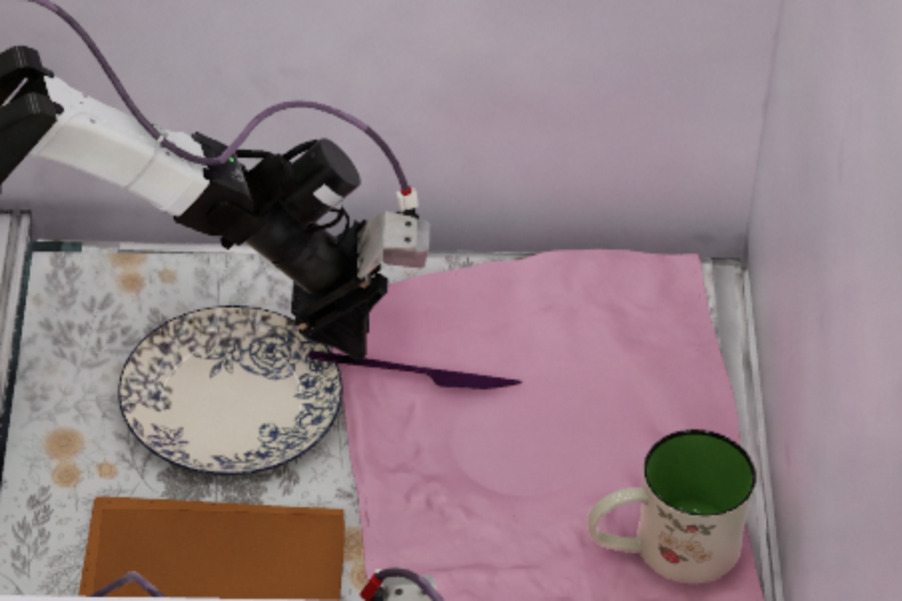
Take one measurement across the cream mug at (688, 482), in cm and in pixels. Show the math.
True span ≈ 13.8 cm
Edges: (649, 564), (714, 431)
Apparent span = sqrt((714 - 649)^2 + (564 - 431)^2) = 148 px
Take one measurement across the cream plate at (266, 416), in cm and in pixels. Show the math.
True span ≈ 21.8 cm
Edges: (118, 390), (342, 390)
Apparent span = 342 - 118 = 224 px
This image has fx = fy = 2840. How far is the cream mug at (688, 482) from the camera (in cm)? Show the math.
Depth = focal length * true span / apparent span = 2840 * 13.8 / 148 = 264.8 cm
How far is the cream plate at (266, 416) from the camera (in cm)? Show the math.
Depth = focal length * true span / apparent span = 2840 * 21.8 / 224 = 276.4 cm
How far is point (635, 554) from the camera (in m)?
2.65
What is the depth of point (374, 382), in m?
2.79
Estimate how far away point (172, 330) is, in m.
2.81
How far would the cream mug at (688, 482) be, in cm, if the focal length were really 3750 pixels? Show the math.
Depth = focal length * true span / apparent span = 3750 * 13.8 / 148 = 349.7 cm
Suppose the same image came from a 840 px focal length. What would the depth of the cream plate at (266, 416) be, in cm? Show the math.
Depth = focal length * true span / apparent span = 840 * 21.8 / 224 = 81.8 cm
